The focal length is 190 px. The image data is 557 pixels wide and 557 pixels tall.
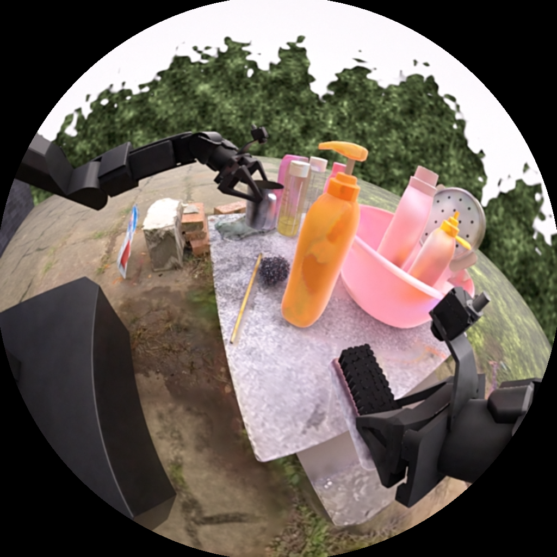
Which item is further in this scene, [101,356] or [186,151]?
[186,151]

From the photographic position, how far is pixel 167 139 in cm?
29.5

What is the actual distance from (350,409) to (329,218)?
7.86 inches

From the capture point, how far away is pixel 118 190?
307 mm

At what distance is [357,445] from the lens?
13.0 centimetres

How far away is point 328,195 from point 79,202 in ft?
1.739

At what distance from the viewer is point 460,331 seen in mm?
73

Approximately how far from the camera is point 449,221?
240 mm

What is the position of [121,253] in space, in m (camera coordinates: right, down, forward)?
(-0.611, -0.098, 0.582)

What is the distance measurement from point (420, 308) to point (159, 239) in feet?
2.765

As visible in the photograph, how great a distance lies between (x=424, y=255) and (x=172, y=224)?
80.7 centimetres

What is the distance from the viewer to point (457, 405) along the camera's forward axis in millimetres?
61

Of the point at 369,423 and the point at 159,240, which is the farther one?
the point at 159,240

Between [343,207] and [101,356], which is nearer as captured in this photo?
[343,207]

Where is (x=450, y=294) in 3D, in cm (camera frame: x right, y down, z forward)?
(10.0, 0.9, 8.2)

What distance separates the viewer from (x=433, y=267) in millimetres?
264

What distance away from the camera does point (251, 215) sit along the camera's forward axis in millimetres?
390
